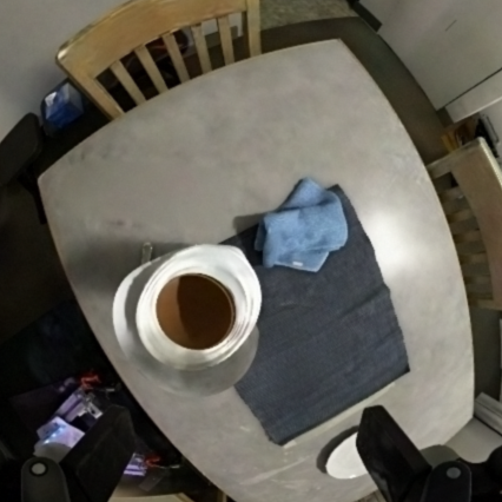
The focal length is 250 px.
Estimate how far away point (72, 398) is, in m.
0.35
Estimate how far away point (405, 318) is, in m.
0.41
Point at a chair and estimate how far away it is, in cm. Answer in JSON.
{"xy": [497, 224], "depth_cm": 33.8}
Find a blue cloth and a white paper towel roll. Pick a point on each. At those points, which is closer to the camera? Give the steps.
Blue cloth: at (315, 206), depth: about 35.8 cm
White paper towel roll: at (180, 304), depth: about 16.0 cm
Comparison: 16.0 < 35.8
Closer to the camera: white paper towel roll
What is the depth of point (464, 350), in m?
0.42
